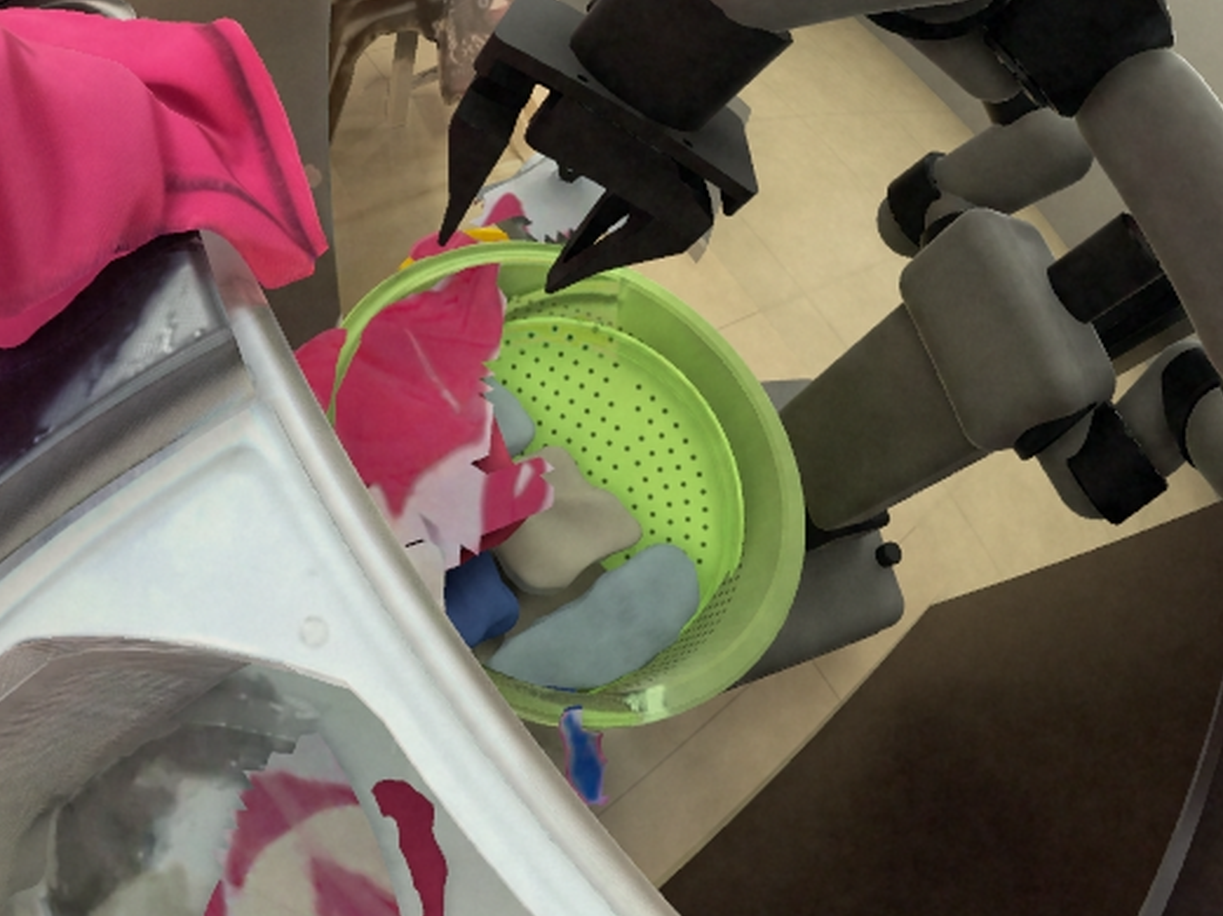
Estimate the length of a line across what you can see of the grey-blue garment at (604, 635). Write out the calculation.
Real size ≈ 8.0 cm
Opposite edges: (578, 596), (629, 673)
Size in the image = √((629 − 578)² + (673 − 596)²) = 92 px
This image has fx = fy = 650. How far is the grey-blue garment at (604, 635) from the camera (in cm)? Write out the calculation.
Depth = focal length × real size ÷ size in the image = 650 × 8.0 ÷ 92 = 56.5 cm
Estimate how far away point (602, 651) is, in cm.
54.2
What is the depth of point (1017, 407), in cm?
46.8
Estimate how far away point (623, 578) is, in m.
0.559
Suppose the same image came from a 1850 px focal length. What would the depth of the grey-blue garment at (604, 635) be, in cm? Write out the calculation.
Depth = focal length × real size ÷ size in the image = 1850 × 8.0 ÷ 92 = 160.9 cm
